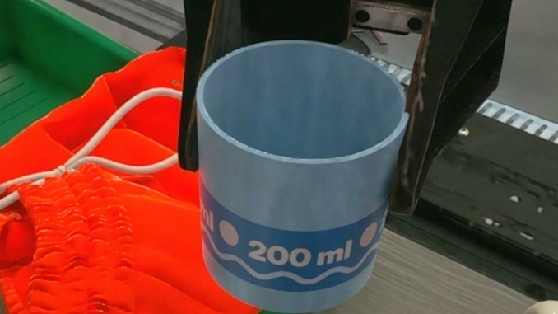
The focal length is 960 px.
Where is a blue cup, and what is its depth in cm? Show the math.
Pixel: (279, 250)
Edges: (302, 40), (302, 313)
Span in pixels = 313 - 40 = 273 px
Real span ~ 9.2 cm
Depth = focal length * real span / span in pixels = 960 * 9.2 / 273 = 32.4 cm
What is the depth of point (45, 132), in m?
0.594
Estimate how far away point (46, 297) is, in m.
0.421
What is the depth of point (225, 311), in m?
0.464
